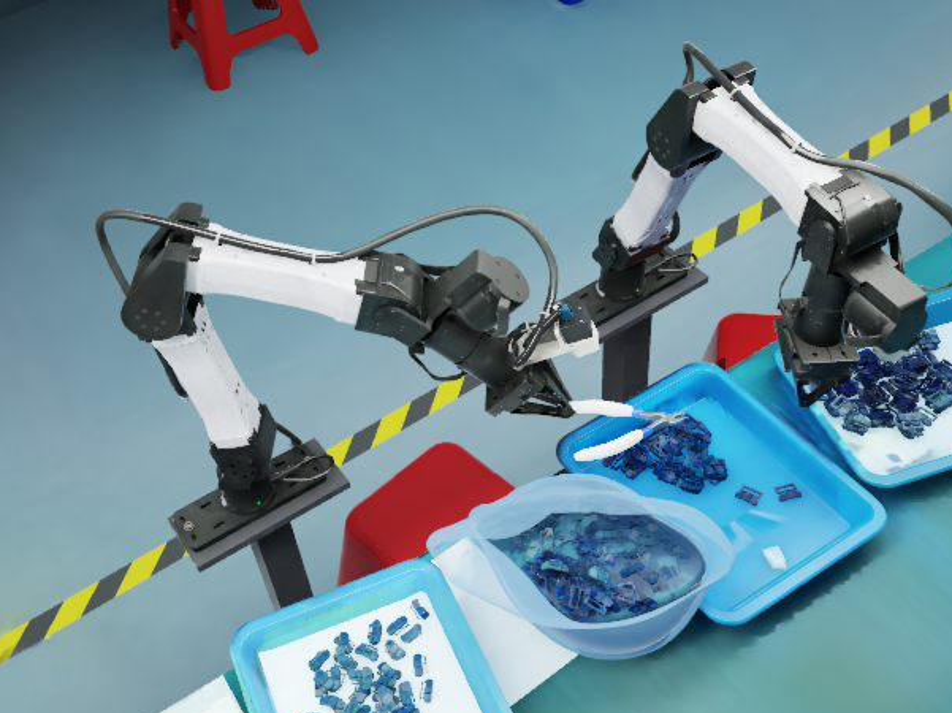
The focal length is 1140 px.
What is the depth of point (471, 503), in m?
1.800
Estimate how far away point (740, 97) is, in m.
1.217
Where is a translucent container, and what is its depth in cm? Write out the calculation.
Location: (493, 537)
Endpoints: (495, 502), (693, 613)
Apparent span = √((693 - 495)² + (613 - 502)²) = 227 px
Physical span ≈ 25.1 cm
Depth = focal length · physical span / apparent span = 1140 · 25.1 / 227 = 126.1 cm
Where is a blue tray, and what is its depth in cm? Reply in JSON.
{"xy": [461, 636], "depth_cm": 128.3}
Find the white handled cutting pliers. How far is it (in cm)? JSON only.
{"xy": [602, 449], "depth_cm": 124.3}
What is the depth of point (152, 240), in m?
1.213
